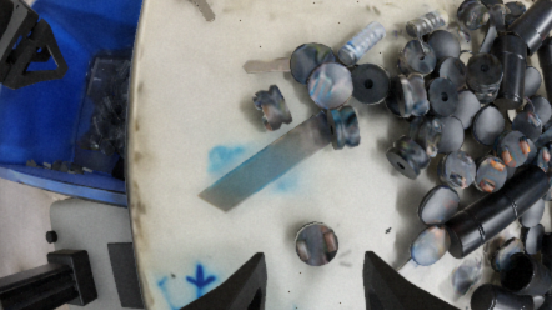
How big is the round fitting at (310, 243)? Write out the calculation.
True size ≈ 2.0 cm
Opposite edges: (295, 243), (338, 243)
Size in the image = 338 - 295 = 43 px
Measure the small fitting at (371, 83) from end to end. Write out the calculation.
True size ≈ 2.0 cm
Opposite edges: (370, 62), (373, 103)
Size in the image = √((373 - 370)² + (103 - 62)²) = 41 px
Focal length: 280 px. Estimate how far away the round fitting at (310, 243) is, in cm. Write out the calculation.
Distance = focal length · true size / size in the image = 280 · 2.0 / 43 = 13.0 cm
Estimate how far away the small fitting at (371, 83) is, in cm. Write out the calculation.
Distance = focal length · true size / size in the image = 280 · 2.0 / 41 = 13.7 cm
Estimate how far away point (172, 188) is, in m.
0.131
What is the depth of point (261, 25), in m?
0.143
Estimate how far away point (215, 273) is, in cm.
12.9
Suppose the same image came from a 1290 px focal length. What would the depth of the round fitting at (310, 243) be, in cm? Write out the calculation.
Distance = focal length · true size / size in the image = 1290 · 2.0 / 43 = 60.0 cm
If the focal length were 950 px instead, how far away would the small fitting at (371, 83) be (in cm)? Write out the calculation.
Distance = focal length · true size / size in the image = 950 · 2.0 / 41 = 46.3 cm
